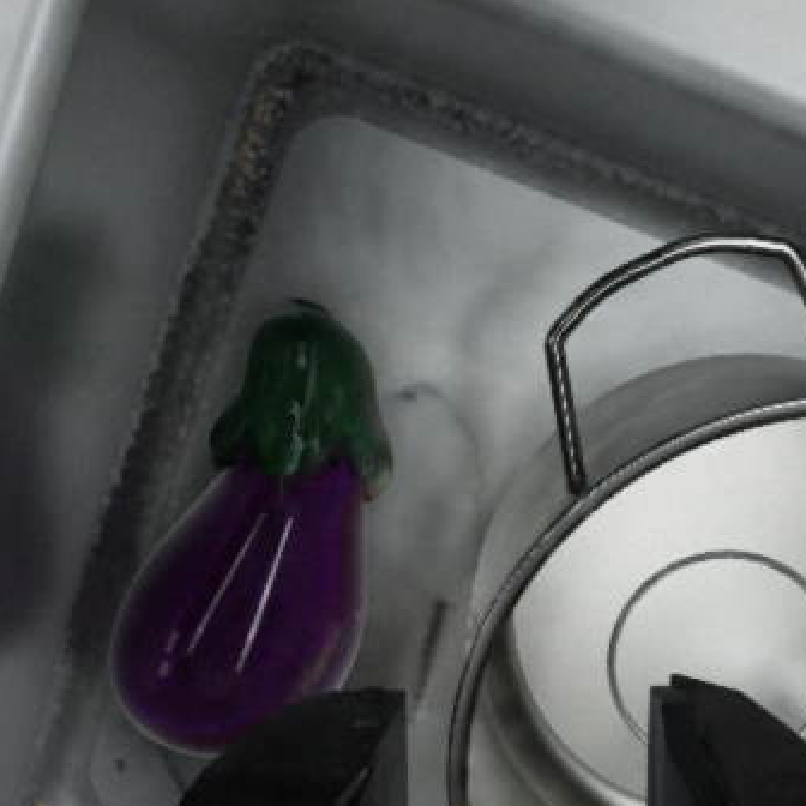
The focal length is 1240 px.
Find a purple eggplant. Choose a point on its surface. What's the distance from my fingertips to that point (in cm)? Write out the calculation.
Where the fingertips would meet: at (522, 771), depth ≈ 15.1 cm
Purple eggplant: at (291, 519), depth ≈ 19.4 cm
Forward = object depth − fingertip depth = 19.4 − 15.1 = 4.3 cm
Right of the fingertips ≈ -3.5 cm
Down from the fingertips ≈ -3.0 cm
Distance = √(forward² + right² + down²) = √(4.3² + (-3.5)² + (-3.0)²) = 6.3 cm
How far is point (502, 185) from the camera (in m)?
0.199
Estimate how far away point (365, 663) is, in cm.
21.6
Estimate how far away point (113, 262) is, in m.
0.166
